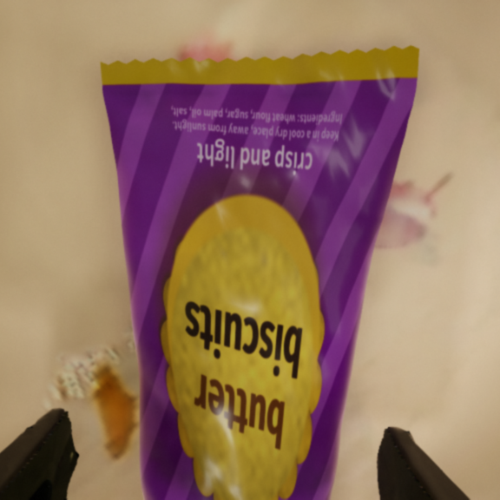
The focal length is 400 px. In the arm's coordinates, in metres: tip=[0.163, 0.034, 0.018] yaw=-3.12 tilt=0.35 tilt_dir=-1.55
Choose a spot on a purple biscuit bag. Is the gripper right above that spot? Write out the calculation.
Purple biscuit bag: pixel (235, 330)
Going straight down, the gripper lands at: (224, 425)
Offset right in the image ≈ 0.002 m
Offset up in the image ≈ 0.024 m
Image right, in the arm's axes = (cos(yaw), sin(yaw)) = (cos(-3.12), sin(-3.12)) = (-1.000, -0.022)
Image up, in the arm's axes = (-sin(yaw), cos(yaw)) = (0.022, -1.000)
Move = offset right · image right + offset up · image up = 0.002 · (-1.000, -0.022) + 0.024 · (0.022, -1.000) = (-0.001, -0.024) m
New position = tip + move = (0.163, 0.034) + (-0.001, -0.024) = (0.162, 0.010) m
Length of the move = √((-0.001)² + (-0.024)²) = 0.024 m
Lined up (within 0.02 m)? 0.024 ≥ 0.02, so no
